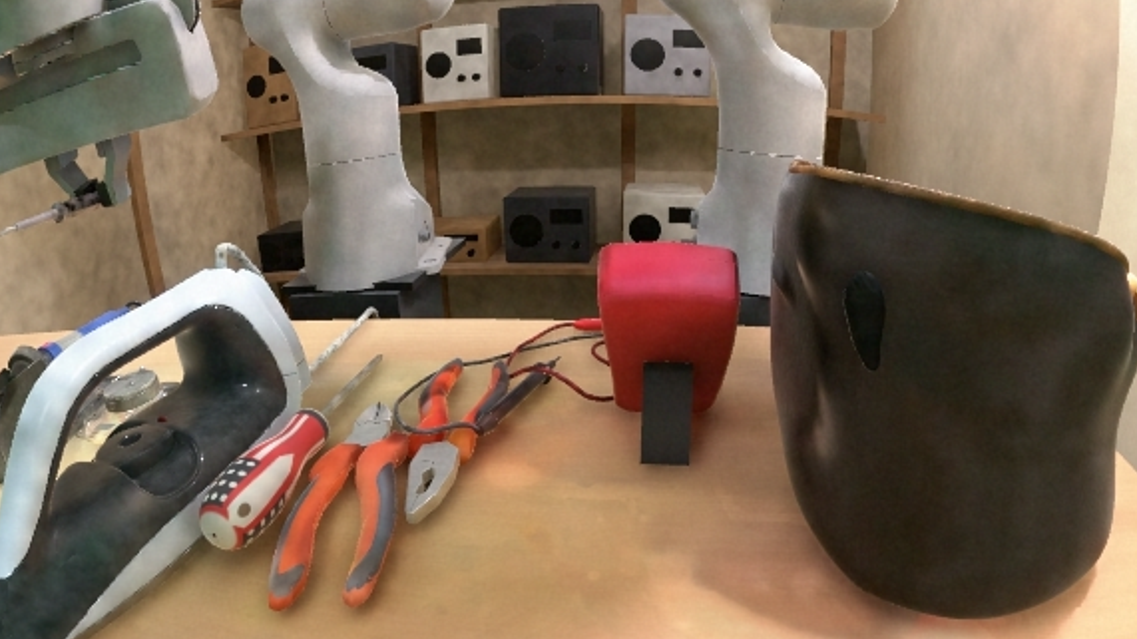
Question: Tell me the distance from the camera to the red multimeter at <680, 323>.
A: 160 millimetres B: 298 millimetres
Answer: B

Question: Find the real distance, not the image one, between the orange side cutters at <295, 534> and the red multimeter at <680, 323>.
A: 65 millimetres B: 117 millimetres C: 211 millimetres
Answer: C

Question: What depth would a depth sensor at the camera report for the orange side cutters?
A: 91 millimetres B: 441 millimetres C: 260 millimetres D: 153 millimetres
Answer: C

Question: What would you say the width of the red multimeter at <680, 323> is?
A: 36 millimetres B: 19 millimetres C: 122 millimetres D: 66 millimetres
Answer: D

